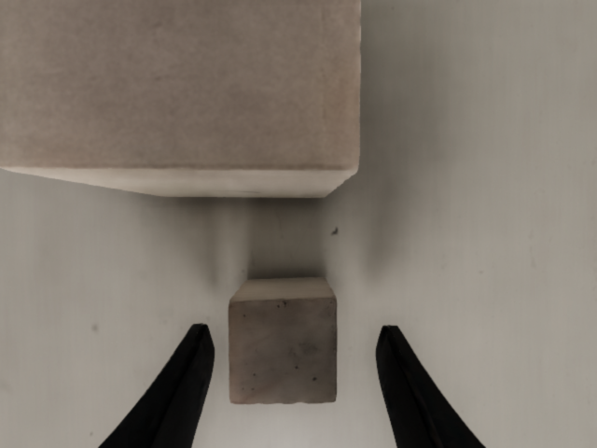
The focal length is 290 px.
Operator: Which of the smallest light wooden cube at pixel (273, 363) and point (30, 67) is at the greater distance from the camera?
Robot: Probably the smallest light wooden cube at pixel (273, 363).
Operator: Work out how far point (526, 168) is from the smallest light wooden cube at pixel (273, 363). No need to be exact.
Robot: My estimate is 0.15 m.
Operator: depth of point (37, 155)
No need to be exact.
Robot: Its depth is about 0.06 m.
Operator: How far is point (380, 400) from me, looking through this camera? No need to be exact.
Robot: 0.15 m from the camera.
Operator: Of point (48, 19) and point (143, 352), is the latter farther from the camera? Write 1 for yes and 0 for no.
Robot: 1
